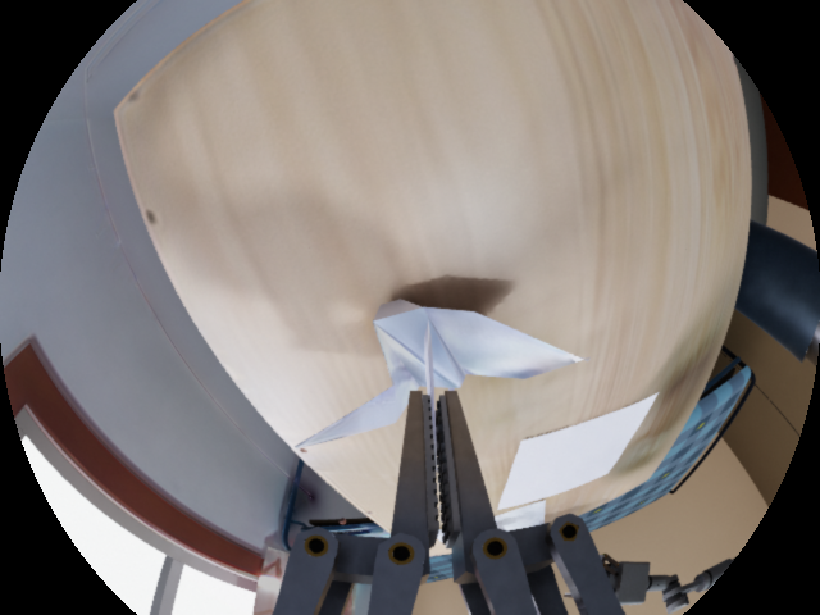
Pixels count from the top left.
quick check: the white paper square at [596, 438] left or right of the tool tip right
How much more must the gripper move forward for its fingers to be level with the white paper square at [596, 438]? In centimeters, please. approximately 9.4 cm
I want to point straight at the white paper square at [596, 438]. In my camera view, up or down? down
